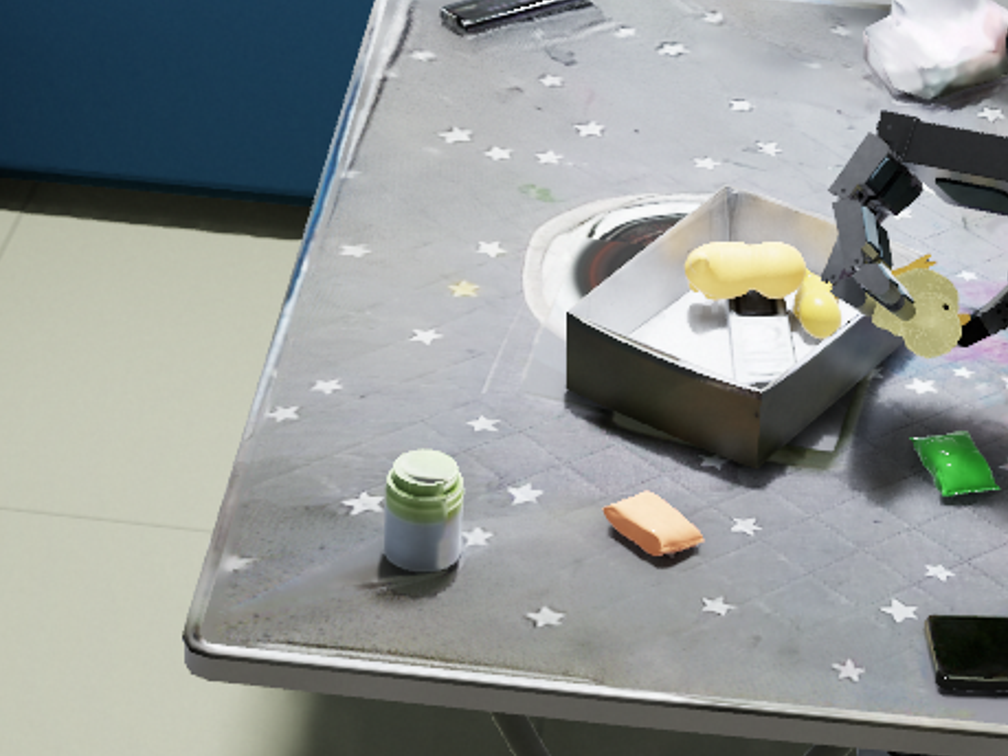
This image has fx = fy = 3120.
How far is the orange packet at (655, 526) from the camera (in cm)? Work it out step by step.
Real size ≈ 6.1 cm
Opposite edges: (621, 501), (685, 549)
Size in pixels = √((685 - 621)² + (549 - 501)²) = 80 px
Distance = focal length × real size / size in pixels = 3120 × 6.1 / 80 = 237.9 cm
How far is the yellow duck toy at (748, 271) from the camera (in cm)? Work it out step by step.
Real size ≈ 9.9 cm
Opposite edges: (685, 271), (805, 271)
Size in pixels = 805 - 685 = 120 px
Distance = focal length × real size / size in pixels = 3120 × 9.9 / 120 = 257.4 cm
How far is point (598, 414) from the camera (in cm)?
244.6
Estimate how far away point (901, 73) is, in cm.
293.2
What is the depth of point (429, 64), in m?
2.948
